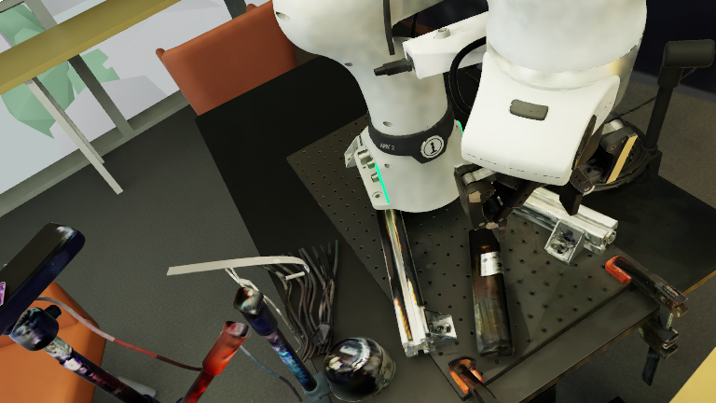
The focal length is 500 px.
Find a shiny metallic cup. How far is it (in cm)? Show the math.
Pixel: (360, 375)
Edge pixels: (328, 383), (388, 353)
Apparent size = √((388 - 328)² + (383 - 353)²) = 67 px
Real size ≈ 8.8 cm
Depth = focal length × real size / apparent size = 500 × 8.8 / 67 = 65.7 cm
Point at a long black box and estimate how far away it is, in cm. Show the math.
Pixel: (484, 294)
Edge pixels: (472, 294), (506, 290)
Apparent size = √((506 - 472)² + (294 - 290)²) = 34 px
Real size ≈ 4.4 cm
Depth = focal length × real size / apparent size = 500 × 4.4 / 34 = 64.7 cm
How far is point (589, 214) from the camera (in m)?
0.70
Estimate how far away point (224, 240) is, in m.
2.19
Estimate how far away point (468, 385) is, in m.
0.61
